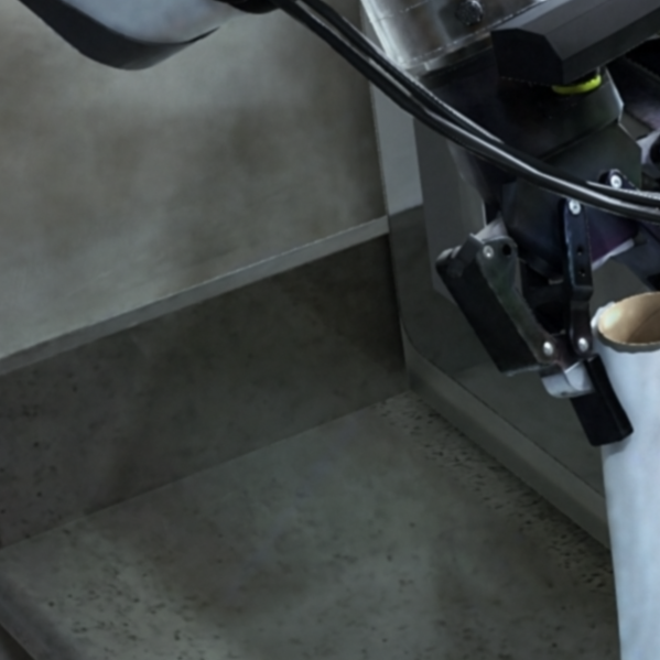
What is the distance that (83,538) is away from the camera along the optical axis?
202.8 cm

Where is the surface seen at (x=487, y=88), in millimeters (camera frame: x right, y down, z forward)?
(64, -99, 1561)

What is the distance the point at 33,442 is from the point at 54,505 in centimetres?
4.2

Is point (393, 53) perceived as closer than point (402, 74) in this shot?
No

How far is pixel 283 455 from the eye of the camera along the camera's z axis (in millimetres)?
2078

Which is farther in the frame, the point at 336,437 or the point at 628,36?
the point at 336,437

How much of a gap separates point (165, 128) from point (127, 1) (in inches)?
19.23

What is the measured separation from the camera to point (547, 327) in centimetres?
159.6

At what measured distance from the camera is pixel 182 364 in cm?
204.0

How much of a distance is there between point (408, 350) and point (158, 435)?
0.145 meters

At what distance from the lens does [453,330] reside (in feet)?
6.590

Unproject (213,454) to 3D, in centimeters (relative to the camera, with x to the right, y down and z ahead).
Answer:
(-6.3, 6.8, 207.3)

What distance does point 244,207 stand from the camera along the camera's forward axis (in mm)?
2043

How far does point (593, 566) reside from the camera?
1.945 metres

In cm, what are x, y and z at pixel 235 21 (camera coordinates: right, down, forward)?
(-4.9, -16.1, 199.5)

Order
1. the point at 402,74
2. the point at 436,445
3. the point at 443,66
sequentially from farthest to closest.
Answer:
1. the point at 436,445
2. the point at 443,66
3. the point at 402,74

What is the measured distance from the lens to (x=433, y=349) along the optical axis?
2.041 meters

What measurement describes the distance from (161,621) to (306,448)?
0.568ft

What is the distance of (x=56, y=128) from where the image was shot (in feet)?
6.454

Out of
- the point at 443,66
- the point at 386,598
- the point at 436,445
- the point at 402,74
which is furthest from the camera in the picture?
the point at 436,445

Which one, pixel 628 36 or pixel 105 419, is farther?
pixel 105 419

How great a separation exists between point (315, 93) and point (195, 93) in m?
0.073

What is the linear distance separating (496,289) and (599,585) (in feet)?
1.339
